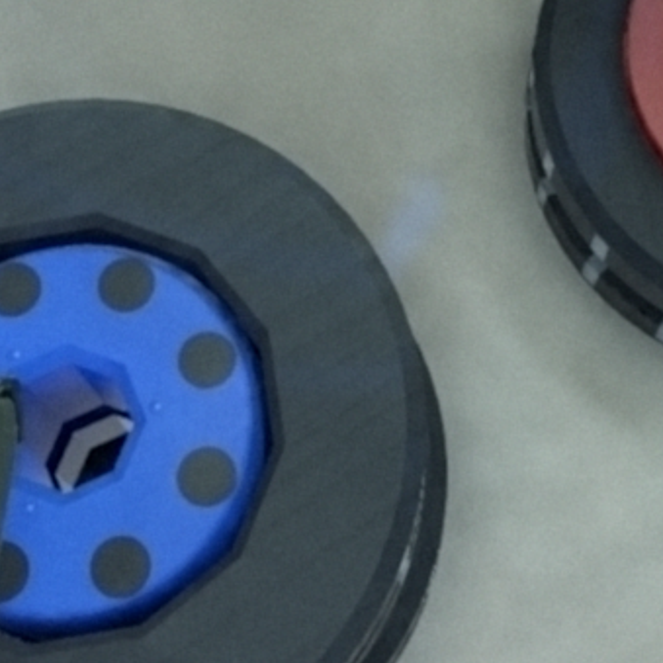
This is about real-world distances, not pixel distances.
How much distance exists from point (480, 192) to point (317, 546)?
0.07 meters

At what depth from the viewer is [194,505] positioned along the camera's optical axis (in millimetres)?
149

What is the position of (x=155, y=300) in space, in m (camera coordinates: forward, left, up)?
(0.155, 0.018, 0.003)

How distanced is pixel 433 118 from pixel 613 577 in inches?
2.61

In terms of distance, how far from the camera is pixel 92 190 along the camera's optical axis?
158 millimetres

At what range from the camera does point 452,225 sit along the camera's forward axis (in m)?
0.20

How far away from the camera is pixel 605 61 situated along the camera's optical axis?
186mm

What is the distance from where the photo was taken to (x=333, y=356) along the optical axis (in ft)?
0.50

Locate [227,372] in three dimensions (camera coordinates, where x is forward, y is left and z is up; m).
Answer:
(0.153, 0.010, -0.004)

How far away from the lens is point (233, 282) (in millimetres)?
154

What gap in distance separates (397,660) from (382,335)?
51mm

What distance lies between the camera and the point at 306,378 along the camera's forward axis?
0.497ft

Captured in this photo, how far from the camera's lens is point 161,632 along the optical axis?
146 mm

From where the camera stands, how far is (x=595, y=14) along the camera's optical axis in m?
0.19

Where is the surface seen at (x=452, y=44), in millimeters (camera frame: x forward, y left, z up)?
(213, -17, 41)

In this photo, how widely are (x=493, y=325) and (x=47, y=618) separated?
0.254ft
